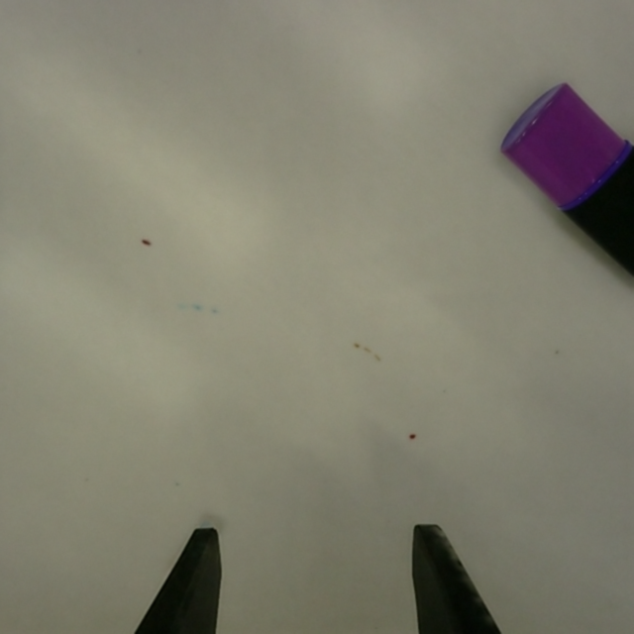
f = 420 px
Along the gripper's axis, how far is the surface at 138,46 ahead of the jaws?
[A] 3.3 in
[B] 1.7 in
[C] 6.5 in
[A]
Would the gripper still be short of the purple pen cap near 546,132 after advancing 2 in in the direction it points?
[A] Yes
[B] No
[A]
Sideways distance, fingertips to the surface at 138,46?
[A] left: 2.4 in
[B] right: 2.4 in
[A]
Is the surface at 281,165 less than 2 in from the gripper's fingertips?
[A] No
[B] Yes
[A]
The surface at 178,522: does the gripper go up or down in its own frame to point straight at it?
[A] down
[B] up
[A]
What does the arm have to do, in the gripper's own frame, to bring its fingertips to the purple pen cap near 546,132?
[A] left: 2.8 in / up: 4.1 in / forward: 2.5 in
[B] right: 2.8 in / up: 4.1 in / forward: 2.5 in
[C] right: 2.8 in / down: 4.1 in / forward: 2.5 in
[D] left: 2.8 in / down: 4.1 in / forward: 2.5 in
[B]
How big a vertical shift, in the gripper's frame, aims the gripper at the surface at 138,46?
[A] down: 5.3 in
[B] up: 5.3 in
[B]
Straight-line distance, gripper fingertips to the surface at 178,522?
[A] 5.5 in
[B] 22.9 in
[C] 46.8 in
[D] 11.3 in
[A]
